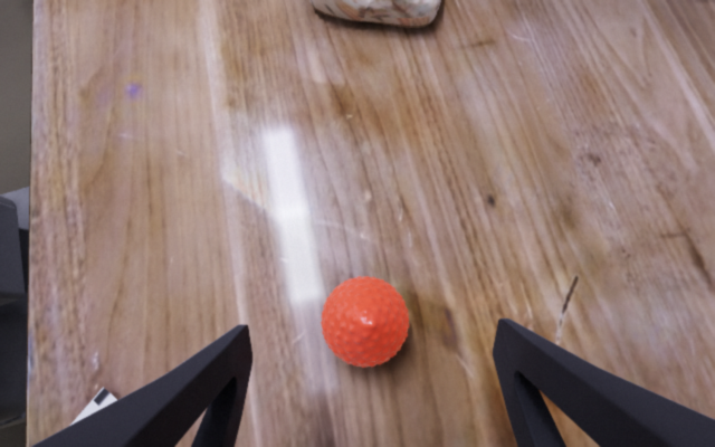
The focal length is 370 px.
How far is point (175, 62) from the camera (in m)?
0.232
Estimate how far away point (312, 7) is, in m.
0.243
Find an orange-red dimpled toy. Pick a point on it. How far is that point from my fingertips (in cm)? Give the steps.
Where the fingertips would meet: at (371, 339), depth ≈ 11.2 cm
Orange-red dimpled toy: at (353, 336), depth ≈ 14.4 cm
Ahead = object depth - fingertip depth = 14.4 - 11.2 = 3.2 cm
Right of the fingertips ≈ -0.6 cm
Down from the fingertips ≈ 0.9 cm
Distance = sqrt(ahead^2 + right^2 + down^2) = sqrt(3.2^2 + (-0.6)^2 + 0.9^2) = 3.4 cm
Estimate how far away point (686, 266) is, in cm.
19.8
